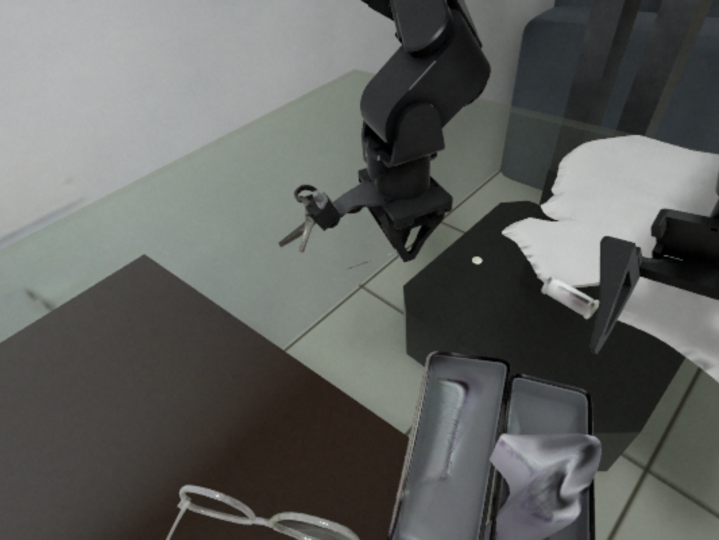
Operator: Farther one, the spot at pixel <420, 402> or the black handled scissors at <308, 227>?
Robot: The black handled scissors at <308, 227>
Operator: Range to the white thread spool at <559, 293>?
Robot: 43.9 cm
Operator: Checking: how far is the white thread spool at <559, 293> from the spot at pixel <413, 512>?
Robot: 25.7 cm
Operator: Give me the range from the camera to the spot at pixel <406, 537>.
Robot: 29.9 cm
